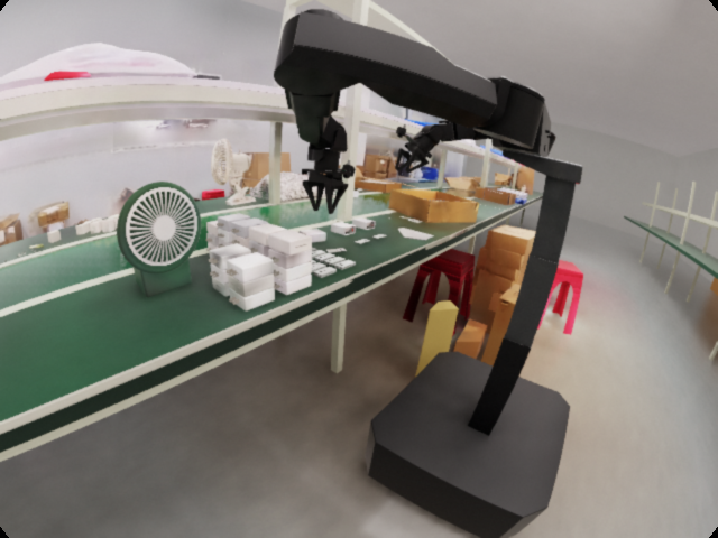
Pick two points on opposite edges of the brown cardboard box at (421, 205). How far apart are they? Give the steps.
Real size: about 42.7 cm
Endpoints: (389, 203), (477, 210)
Size in the image = sqrt((477 - 389)^2 + (210 - 203)^2) = 88 px
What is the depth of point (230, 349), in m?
0.43
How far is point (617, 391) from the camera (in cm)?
122.0
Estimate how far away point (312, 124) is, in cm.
52.3
